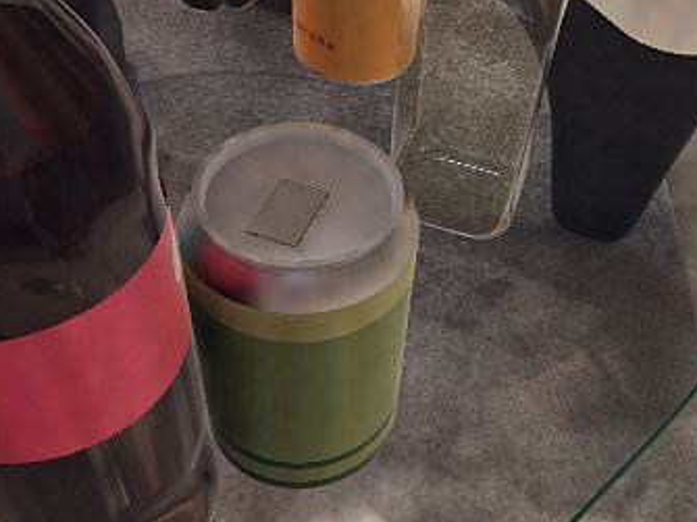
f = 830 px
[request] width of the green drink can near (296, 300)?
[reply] about 63 mm
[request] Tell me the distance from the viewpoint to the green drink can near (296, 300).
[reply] about 209 mm
